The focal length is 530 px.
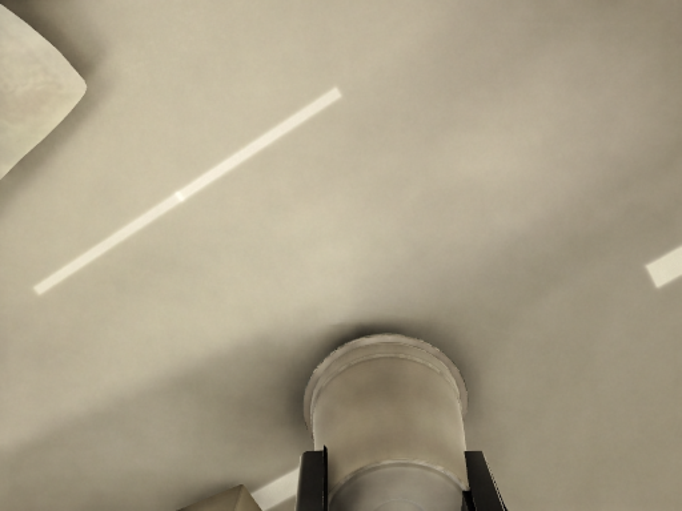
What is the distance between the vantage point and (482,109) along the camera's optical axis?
0.477 ft

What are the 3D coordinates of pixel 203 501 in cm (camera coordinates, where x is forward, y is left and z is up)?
(17.9, 4.7, -8.3)

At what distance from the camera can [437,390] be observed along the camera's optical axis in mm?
142

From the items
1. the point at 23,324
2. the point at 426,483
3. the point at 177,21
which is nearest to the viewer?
the point at 426,483

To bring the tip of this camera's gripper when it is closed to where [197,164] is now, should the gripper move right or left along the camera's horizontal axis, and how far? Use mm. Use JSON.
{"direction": "left", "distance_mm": 54}

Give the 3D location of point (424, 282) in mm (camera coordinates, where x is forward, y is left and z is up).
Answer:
(159, -25, -8)

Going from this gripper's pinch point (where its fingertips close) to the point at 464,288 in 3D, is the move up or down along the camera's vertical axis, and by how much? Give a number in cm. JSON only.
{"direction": "up", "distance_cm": 4.8}

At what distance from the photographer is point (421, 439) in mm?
121

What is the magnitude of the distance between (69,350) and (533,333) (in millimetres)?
144

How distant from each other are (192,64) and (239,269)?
2.30 inches

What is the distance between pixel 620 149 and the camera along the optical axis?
148 mm

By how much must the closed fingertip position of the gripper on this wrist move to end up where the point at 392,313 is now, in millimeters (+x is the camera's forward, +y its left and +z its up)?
(26, -2, 40)

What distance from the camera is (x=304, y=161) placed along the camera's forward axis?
0.149m

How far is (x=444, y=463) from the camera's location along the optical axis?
11.7 cm

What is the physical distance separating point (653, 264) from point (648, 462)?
0.229 ft

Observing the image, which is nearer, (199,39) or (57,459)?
(199,39)

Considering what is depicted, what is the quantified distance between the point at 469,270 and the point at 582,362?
48 mm

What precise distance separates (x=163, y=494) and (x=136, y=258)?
0.084m

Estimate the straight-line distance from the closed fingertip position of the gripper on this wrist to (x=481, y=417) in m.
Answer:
0.049

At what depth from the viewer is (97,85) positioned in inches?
5.66

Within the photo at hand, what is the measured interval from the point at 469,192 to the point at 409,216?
0.018 metres

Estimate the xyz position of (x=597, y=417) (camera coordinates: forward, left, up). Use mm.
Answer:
(172, -83, -52)

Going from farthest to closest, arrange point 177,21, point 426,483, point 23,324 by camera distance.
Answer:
1. point 23,324
2. point 177,21
3. point 426,483

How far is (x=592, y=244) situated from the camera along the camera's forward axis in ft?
0.511

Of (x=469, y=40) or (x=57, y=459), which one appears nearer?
(x=469, y=40)

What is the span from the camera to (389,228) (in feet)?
0.507
